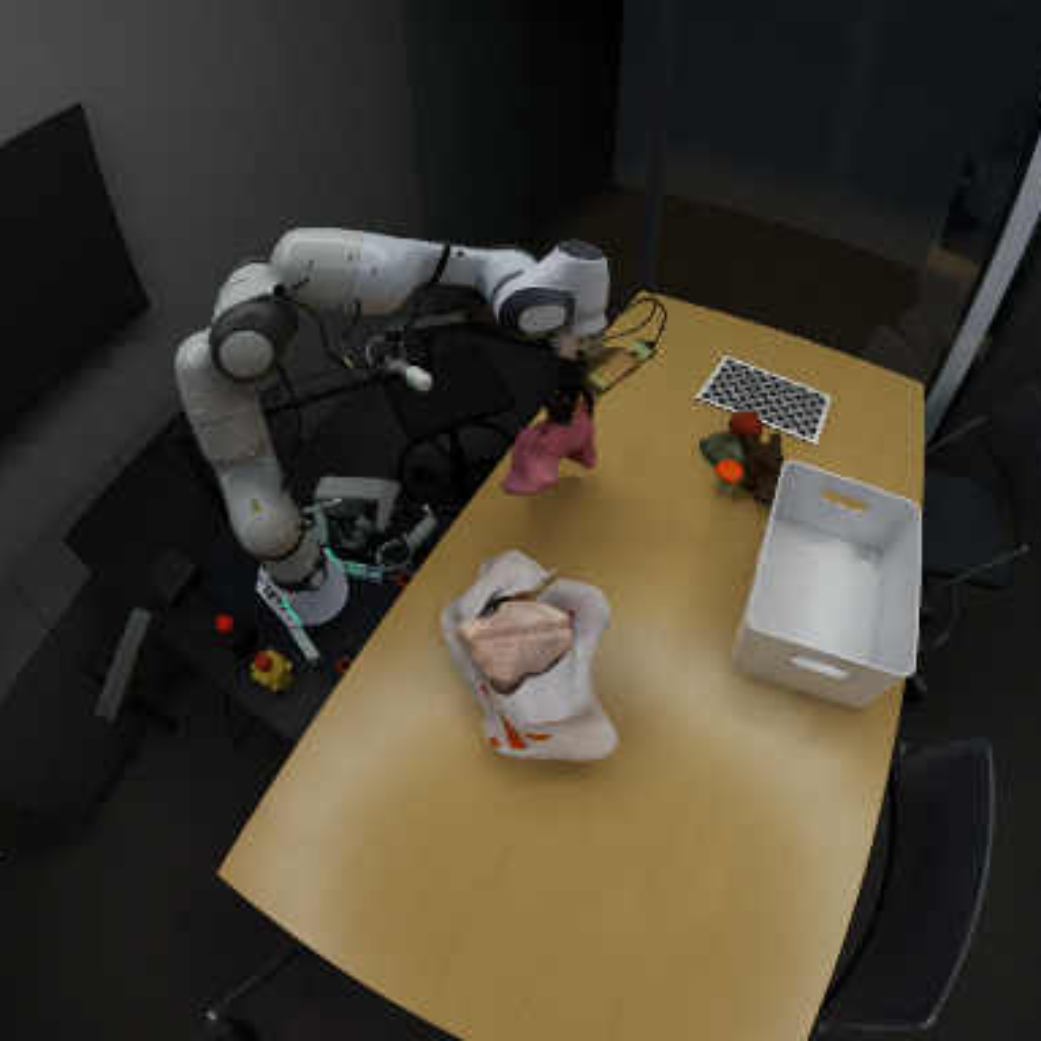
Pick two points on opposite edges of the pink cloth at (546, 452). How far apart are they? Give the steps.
Physical span: about 16.5 cm
Opposite edges: (509, 469), (593, 432)
Span in the image = sqrt((593 - 509)^2 + (469 - 432)^2) = 92 px
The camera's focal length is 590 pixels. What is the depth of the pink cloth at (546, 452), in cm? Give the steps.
Depth = focal length * physical span / span in the image = 590 * 16.5 / 92 = 105.8 cm
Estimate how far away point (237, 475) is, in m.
0.811
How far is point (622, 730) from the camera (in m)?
0.889
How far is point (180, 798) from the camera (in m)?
1.556
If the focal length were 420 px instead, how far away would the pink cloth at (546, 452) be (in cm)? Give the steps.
Depth = focal length * physical span / span in the image = 420 * 16.5 / 92 = 75.3 cm
